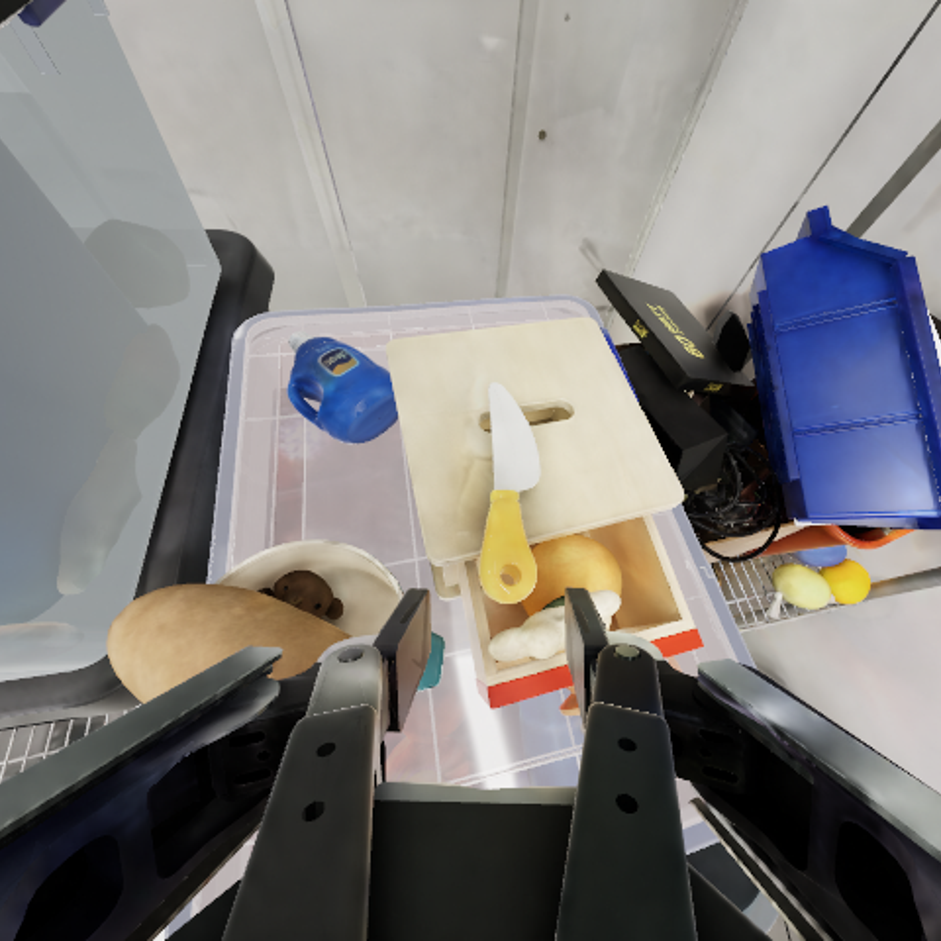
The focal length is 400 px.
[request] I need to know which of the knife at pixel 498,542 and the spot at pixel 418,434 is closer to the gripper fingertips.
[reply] Between the spot at pixel 418,434 and the knife, the end-of-arm tool is nearest to the knife.
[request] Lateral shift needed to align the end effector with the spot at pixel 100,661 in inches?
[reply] The arm's lateral step to align the jaws with the spot at pixel 100,661 is 11.8 inches left.
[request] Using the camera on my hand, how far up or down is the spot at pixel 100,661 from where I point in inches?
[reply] In the gripper frame, the vertical correction needed to align with the spot at pixel 100,661 is 4.5 inches down.
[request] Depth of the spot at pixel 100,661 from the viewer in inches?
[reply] Measured from the camera, the spot at pixel 100,661 is 11.6 inches away.
